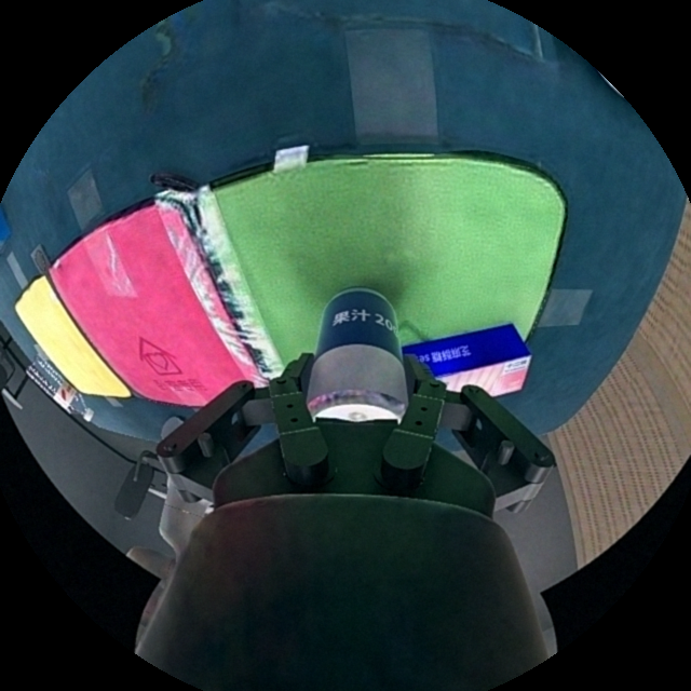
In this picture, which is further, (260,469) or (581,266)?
(581,266)

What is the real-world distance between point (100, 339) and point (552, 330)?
58.4 cm

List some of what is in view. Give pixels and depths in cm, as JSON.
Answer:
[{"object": "yellow mat", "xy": [94, 376], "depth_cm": 32.5}, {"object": "pink mat", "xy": [185, 354], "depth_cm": 26.4}, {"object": "clear water bottle", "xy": [67, 391], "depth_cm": 35.3}]

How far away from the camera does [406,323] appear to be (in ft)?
0.730

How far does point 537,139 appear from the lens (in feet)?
0.332

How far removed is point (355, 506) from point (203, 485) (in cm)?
6.2

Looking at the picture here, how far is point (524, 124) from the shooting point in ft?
0.315

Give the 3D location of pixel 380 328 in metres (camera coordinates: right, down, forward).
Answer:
(0.020, -0.010, 0.148)

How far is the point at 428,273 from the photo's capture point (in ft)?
0.612

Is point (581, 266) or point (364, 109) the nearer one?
point (364, 109)

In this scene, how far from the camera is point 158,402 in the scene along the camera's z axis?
356mm

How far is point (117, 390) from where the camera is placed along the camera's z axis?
1.145 feet

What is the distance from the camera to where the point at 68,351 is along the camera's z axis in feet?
0.915

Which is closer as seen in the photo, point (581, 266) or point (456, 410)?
point (456, 410)

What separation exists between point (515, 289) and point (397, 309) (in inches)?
4.32

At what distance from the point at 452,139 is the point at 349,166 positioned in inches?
2.78

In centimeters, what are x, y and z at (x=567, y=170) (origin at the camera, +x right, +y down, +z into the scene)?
(16.8, -13.3, 10.9)

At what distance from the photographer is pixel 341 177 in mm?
139
